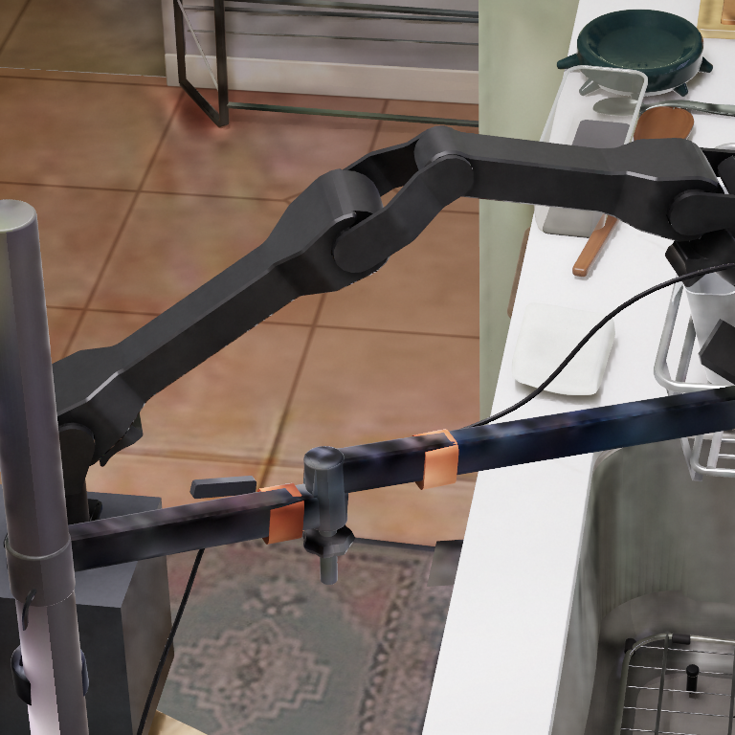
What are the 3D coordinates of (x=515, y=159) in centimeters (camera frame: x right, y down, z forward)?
(10.8, -15.2, 200.8)

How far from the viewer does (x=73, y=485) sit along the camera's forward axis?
81.78 inches

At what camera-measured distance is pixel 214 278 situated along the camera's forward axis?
206.0cm

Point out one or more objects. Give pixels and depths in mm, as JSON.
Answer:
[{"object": "sink rack", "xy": [677, 639], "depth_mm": 2371}]

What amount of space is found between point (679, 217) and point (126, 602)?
0.513 m

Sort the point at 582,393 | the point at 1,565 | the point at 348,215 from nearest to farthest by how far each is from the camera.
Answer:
1. the point at 348,215
2. the point at 1,565
3. the point at 582,393

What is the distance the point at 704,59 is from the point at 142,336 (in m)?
0.897

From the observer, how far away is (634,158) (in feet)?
6.705

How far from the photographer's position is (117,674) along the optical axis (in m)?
2.129

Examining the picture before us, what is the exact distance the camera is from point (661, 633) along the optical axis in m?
2.397

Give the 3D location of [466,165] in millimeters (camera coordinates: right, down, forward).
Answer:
(72, -147, 1994)

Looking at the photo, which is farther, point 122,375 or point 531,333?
point 531,333

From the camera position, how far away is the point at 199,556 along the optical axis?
67.06 inches

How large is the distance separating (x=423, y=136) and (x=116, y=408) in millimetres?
307

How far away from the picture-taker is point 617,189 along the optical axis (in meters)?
2.033

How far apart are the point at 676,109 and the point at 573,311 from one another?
403 millimetres

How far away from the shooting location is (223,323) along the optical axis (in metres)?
2.044

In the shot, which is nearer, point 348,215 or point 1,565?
point 348,215
